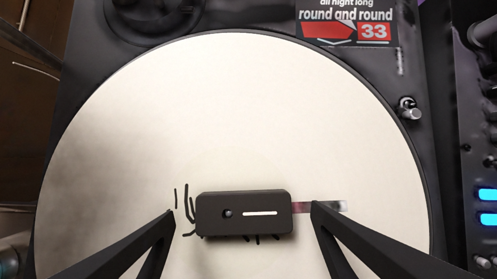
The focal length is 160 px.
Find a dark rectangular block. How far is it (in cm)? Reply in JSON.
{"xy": [251, 214], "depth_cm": 11.2}
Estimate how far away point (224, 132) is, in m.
0.130
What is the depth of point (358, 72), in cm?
15.0
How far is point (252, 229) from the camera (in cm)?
11.1
